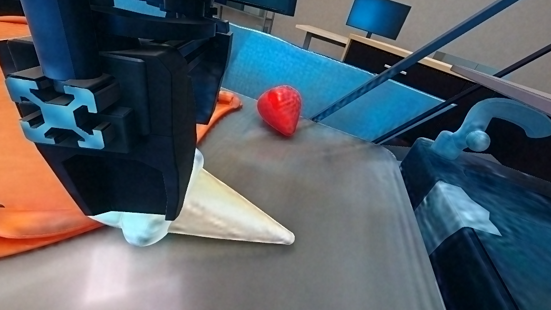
Input: Ignore everything else; how wide is the red strawberry (centimetres)? No need to be exact.
Output: 4
Input: What's the range from the camera to the toy tap (centimetres)? No need to be exact.
Output: 17
Input: Compute the norm of the vector from the red strawberry at pixel x=283, y=113 to the toy tap at pixel x=471, y=127. Use centimetres. No need to be exact.
Output: 14
Input: What's the distance from my viewpoint to the red strawberry (centimetres)? No need to be exact.
Output: 19
